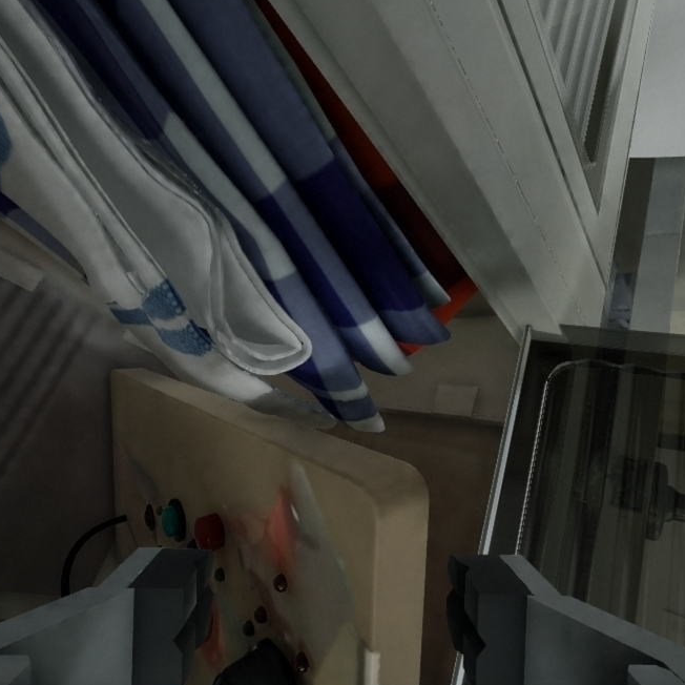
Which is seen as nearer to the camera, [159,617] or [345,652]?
[159,617]

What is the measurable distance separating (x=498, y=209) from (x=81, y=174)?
0.10m

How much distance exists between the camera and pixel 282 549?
11.6 cm

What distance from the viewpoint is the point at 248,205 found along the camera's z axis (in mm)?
100

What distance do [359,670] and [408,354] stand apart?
0.354 feet

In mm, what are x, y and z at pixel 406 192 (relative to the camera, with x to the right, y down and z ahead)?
(18, -41, 111)

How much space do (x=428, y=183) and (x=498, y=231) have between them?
23 millimetres

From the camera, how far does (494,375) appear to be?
187mm

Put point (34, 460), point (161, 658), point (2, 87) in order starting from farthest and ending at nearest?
point (34, 460) → point (2, 87) → point (161, 658)

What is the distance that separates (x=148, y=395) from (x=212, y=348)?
11.6 cm

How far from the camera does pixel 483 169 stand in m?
0.10

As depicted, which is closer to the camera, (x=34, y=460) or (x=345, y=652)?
(x=345, y=652)

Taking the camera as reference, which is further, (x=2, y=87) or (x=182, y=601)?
(x=2, y=87)

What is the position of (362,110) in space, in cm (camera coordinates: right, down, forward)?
(0.4, -4.7, 8.4)

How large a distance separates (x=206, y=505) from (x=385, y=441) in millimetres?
100

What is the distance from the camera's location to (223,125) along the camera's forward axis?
3.47 inches

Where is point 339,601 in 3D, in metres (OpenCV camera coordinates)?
(-0.001, 0.066, 0.096)

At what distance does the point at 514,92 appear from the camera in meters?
0.11

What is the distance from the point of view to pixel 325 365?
0.12 metres

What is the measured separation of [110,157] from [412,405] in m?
0.16

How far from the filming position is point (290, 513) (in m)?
0.11

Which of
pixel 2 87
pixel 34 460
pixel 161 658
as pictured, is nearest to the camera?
pixel 161 658

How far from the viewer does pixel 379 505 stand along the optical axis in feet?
0.29
